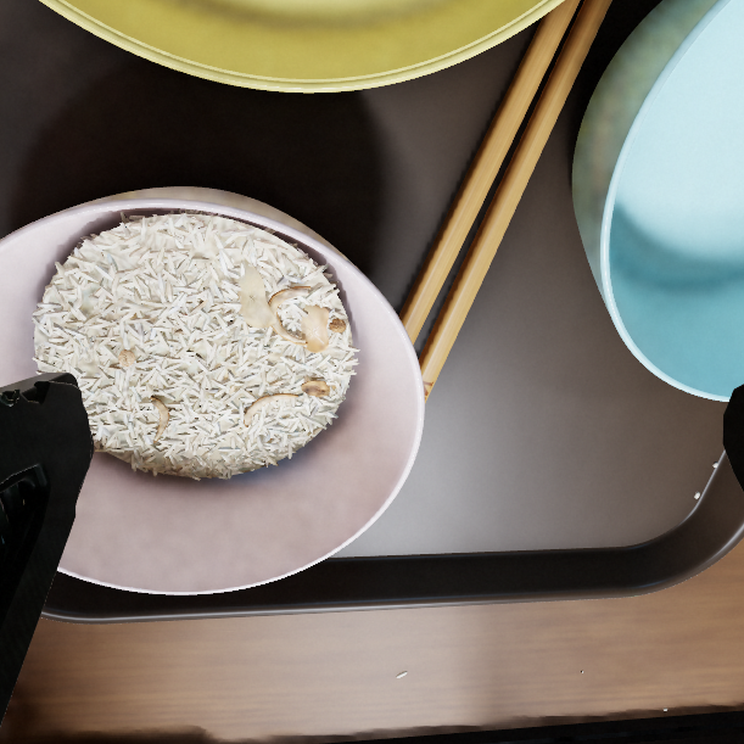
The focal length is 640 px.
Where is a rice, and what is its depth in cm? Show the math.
Position in the image: (242, 378)
Opposite edges: (34, 331), (357, 358)
Size in pixels = sqrt((357 - 34)^2 + (358 - 331)^2) = 324 px
Physical size: about 9.0 cm
Distance from the camera = focal length * physical size / size in pixels = 640 * 9.0 / 324 = 17.8 cm
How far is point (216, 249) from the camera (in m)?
0.167
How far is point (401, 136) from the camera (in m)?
0.173
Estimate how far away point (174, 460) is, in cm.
20.0
